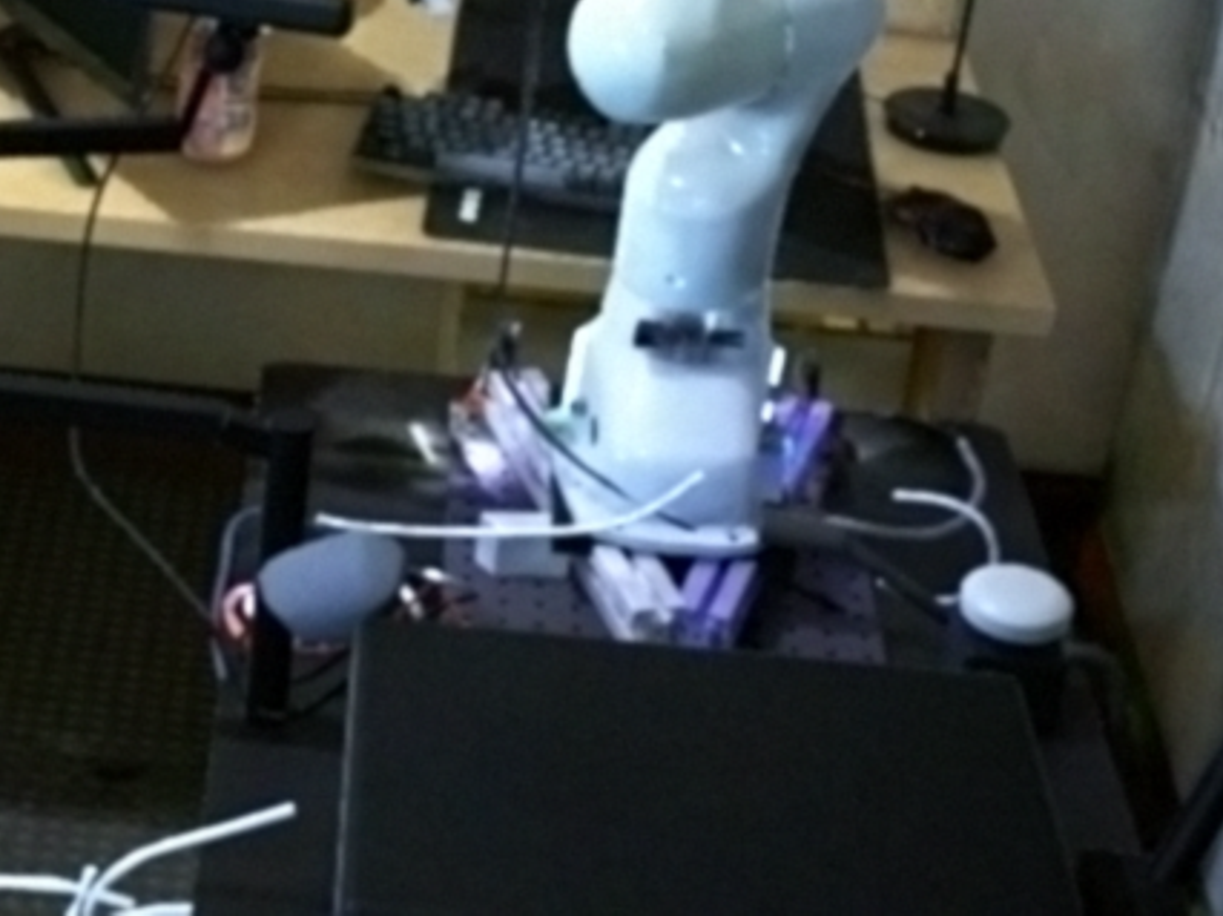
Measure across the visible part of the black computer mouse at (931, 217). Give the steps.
Real size: about 11.0 cm
Edges: (884, 196), (995, 247)
Size in pixels = sqrt((995 - 884)^2 + (247 - 196)^2) = 122 px
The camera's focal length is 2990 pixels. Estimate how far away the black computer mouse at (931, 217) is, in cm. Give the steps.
Depth = focal length * real size / size in pixels = 2990 * 11.0 / 122 = 269.6 cm
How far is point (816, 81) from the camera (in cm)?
205.4
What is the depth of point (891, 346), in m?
2.78
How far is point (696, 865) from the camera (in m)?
1.64
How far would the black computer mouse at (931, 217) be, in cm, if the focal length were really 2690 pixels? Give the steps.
Depth = focal length * real size / size in pixels = 2690 * 11.0 / 122 = 242.5 cm
